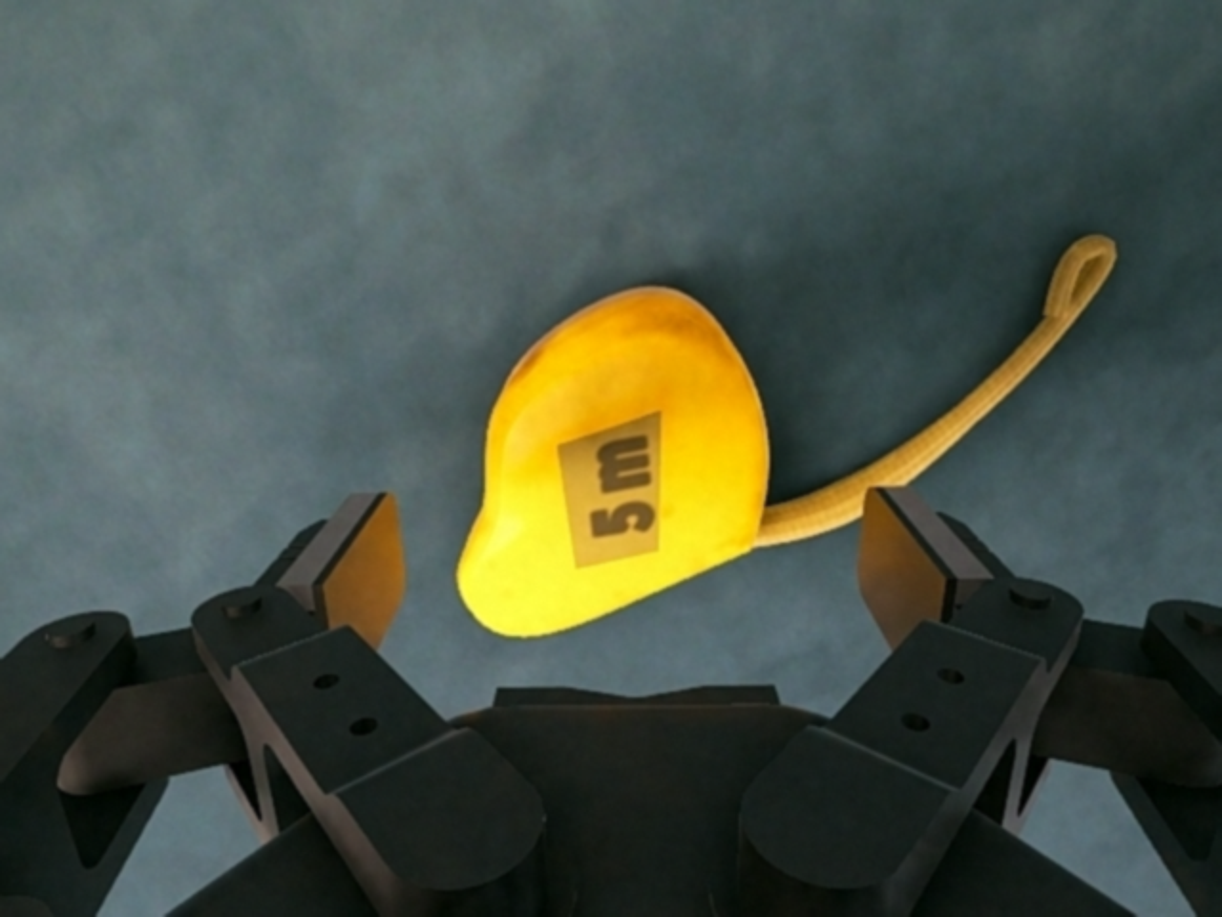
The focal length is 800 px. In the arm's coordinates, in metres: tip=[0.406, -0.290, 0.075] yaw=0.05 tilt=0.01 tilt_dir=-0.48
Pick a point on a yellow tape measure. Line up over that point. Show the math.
Yellow tape measure: pixel (638, 413)
Spot straight below the gripper: (626, 458)
Error right in the image ≈ 0.004 m
Error up in the image ≈ 0.011 m
Image right, in the arm's axes = (cos(yaw), sin(yaw)) = (cos(0.05), sin(0.05)) = (0.999, 0.050)
Image up, in the arm's axes = (-sin(yaw), cos(yaw)) = (-0.050, 0.999)
Move = error right * image right + error up * image up = 0.004 * (0.999, 0.050) + 0.011 * (-0.050, 0.999) = (0.003, 0.011) m
Goal = tip + move = (0.406, -0.290) + (0.003, 0.011) = (0.409, -0.279) m
Length of the move = sqrt(0.003^2 + 0.011^2) = 0.011 m
Lined up before moving (within 0.02 m)? 0.011 < 0.02, so yes
